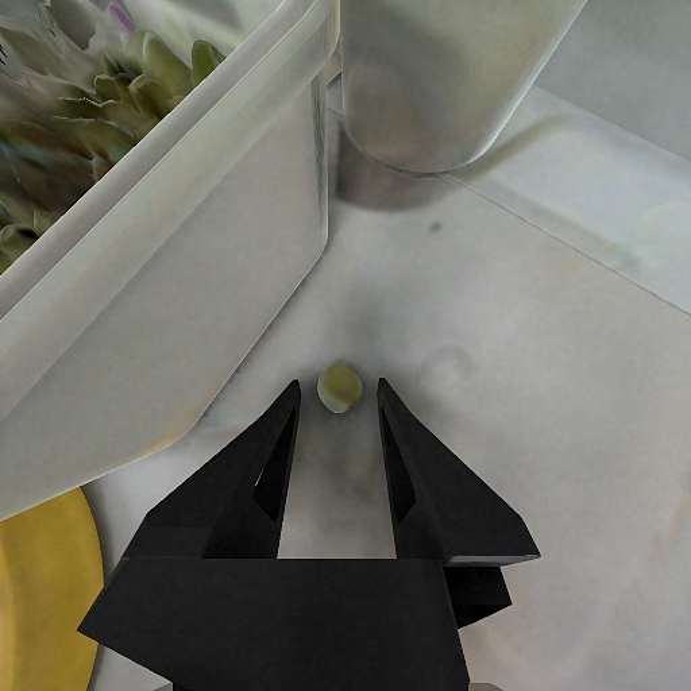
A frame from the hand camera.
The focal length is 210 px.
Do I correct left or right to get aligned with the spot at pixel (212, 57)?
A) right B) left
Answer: B
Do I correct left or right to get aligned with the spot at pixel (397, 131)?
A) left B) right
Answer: B
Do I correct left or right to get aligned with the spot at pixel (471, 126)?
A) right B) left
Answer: A
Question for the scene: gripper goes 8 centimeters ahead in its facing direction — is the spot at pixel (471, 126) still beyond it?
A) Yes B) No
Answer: A
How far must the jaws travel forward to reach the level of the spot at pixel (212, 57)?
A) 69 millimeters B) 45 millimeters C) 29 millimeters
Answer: A
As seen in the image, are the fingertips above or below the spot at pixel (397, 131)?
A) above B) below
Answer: B
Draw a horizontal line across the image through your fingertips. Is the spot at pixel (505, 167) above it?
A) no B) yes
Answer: B
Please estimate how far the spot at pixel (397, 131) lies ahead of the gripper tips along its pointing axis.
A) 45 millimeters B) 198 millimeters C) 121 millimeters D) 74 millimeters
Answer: C
